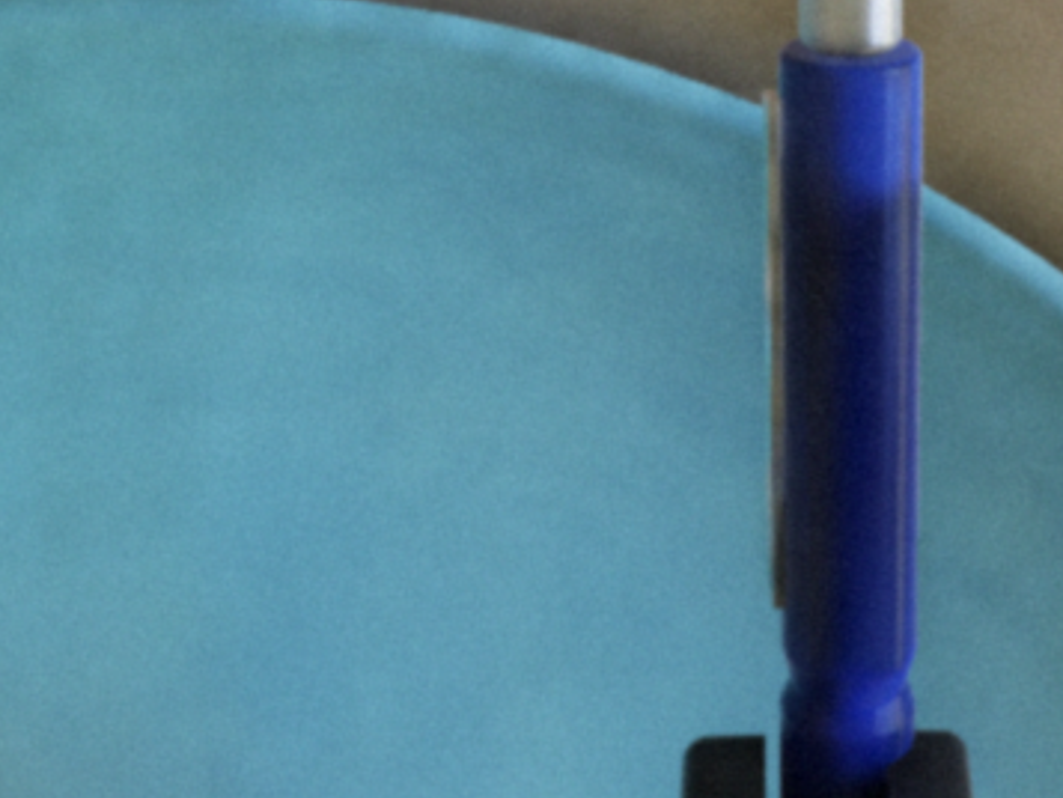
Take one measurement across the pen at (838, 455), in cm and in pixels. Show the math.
True span ≈ 1.1 cm
Opposite edges: (765, 455), (920, 455)
Span in the image = 920 - 765 = 155 px
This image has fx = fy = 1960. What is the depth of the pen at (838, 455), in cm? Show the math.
Depth = focal length · true span / span in the image = 1960 · 1.1 / 155 = 13.9 cm
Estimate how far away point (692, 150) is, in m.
0.177
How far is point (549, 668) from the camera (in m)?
0.211
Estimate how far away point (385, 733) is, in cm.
21.4
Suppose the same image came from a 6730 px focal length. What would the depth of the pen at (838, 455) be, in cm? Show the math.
Depth = focal length · true span / span in the image = 6730 · 1.1 / 155 = 47.8 cm
